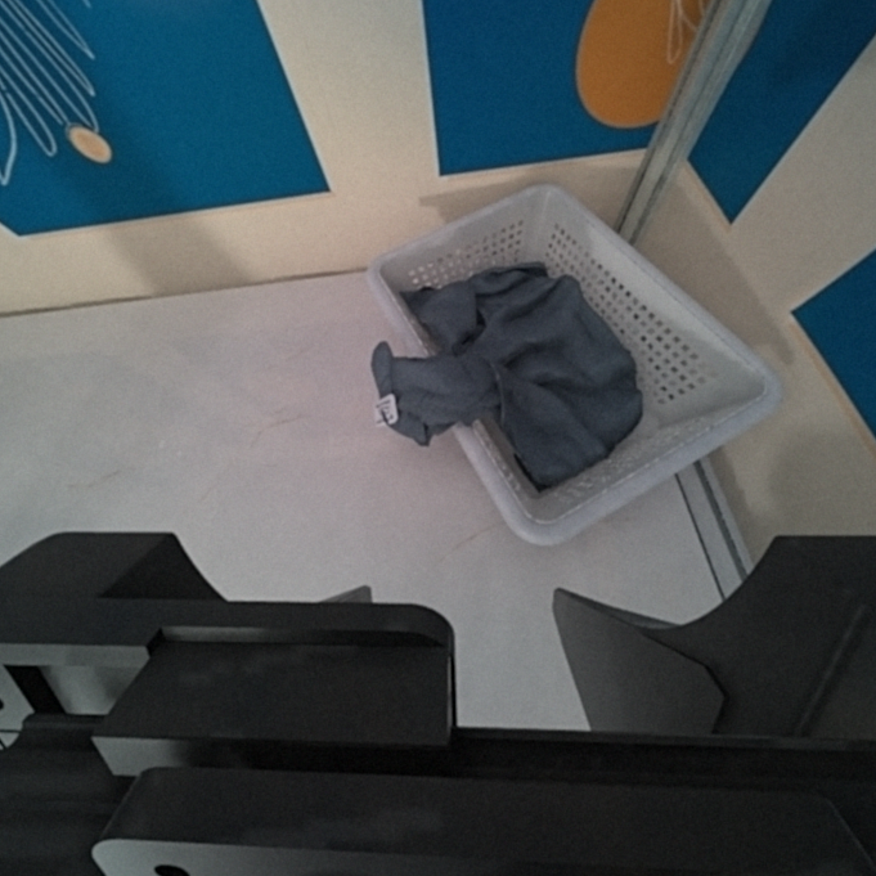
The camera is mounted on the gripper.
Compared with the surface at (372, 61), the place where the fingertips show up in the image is lower.
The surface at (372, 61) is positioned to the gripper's left.
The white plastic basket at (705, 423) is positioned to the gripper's right.
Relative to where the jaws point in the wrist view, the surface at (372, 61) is 297 mm up.
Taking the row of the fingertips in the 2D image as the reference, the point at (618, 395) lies above it.
